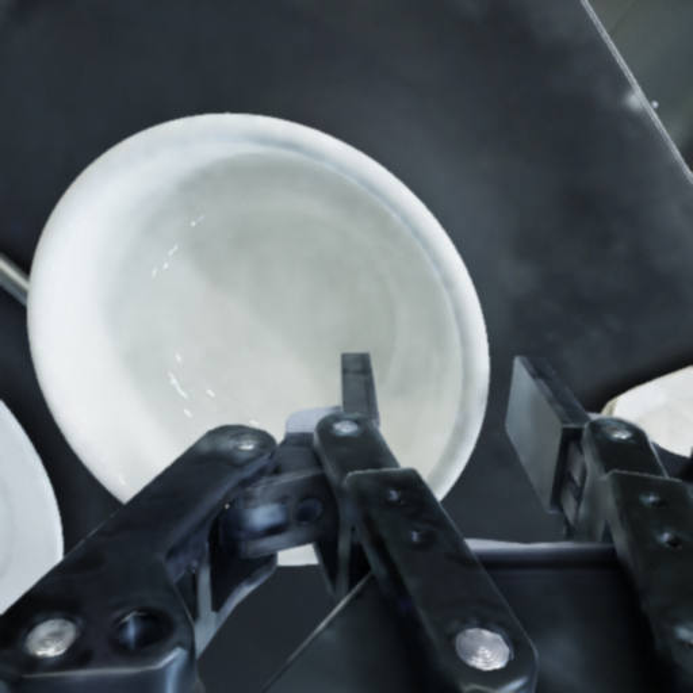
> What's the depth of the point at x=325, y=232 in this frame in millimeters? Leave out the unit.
218
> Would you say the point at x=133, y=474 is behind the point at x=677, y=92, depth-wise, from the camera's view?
No
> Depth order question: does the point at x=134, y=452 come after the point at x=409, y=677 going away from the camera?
Yes
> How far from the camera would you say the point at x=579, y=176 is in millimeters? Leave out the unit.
205
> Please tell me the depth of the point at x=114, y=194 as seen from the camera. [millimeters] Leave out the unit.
178
